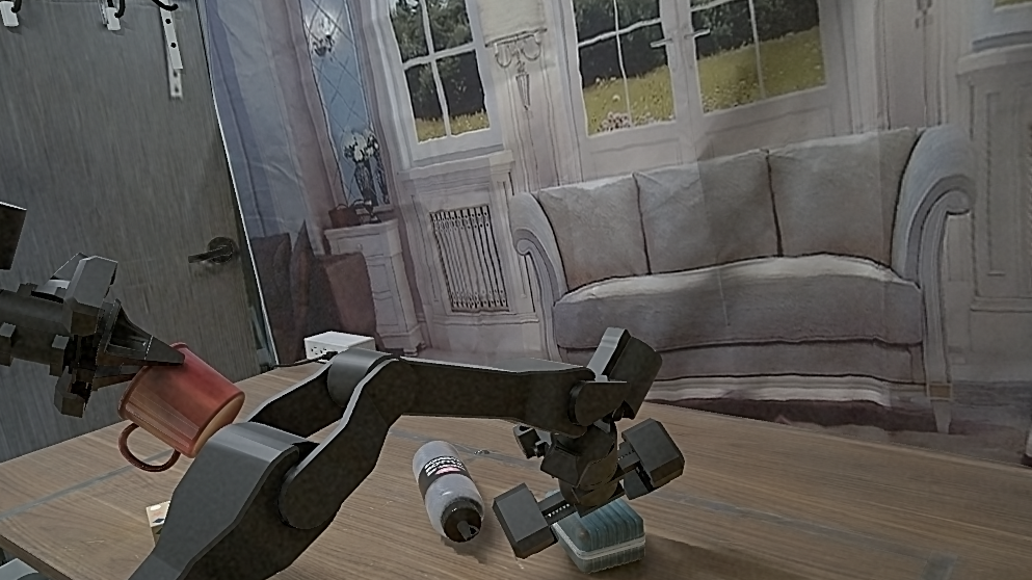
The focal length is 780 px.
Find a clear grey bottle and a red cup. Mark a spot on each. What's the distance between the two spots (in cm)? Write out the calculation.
Clear grey bottle: at (439, 468), depth ≈ 92.4 cm
Red cup: at (155, 395), depth ≈ 73.3 cm
Offset across the image ≈ 26.0 cm
Depth offset = 92.4 - 73.3 = 19.1 cm
Distance = sqrt(offset across the image^2 + depth offset^2) = sqrt(26.0^2 + 19.1^2) = 32.3 cm
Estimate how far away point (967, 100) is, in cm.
87.9
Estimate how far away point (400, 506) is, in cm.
97.2
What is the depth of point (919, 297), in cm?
96.0
